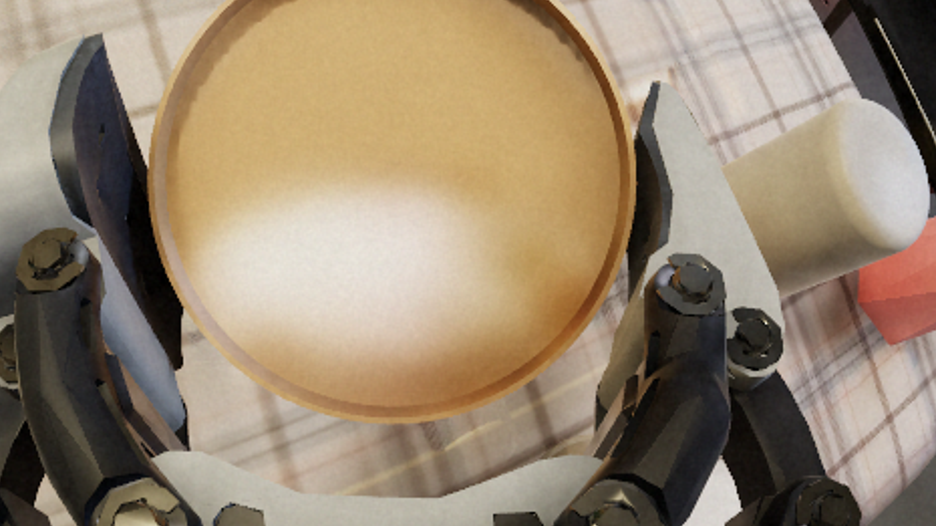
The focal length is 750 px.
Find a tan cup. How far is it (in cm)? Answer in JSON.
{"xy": [335, 164], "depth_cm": 11.3}
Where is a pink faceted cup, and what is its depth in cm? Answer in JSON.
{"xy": [934, 285], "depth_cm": 31.9}
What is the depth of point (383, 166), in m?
0.11
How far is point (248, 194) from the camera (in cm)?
11.3
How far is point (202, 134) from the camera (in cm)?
11.3
